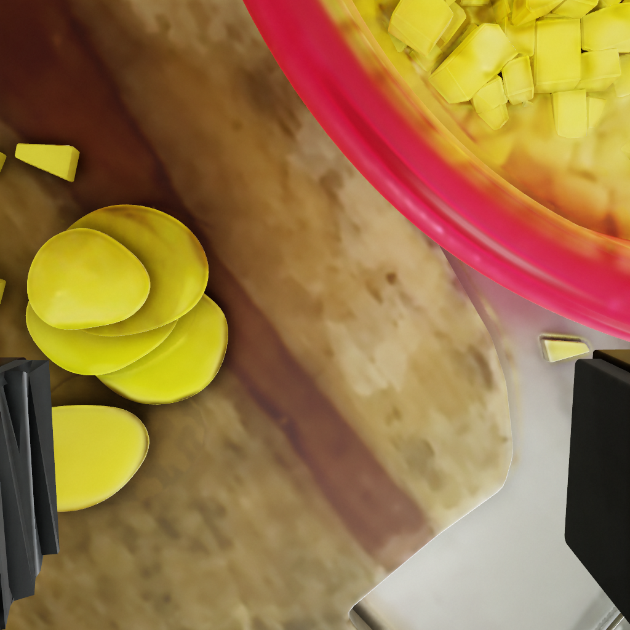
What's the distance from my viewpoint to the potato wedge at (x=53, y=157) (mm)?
219 mm
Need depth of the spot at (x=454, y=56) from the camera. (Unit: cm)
20.3 cm
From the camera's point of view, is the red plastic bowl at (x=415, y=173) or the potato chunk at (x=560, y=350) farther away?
the potato chunk
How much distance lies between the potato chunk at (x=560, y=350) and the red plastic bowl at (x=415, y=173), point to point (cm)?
16.7 cm
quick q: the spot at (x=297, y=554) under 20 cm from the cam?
no
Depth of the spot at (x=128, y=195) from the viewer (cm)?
23.3 cm
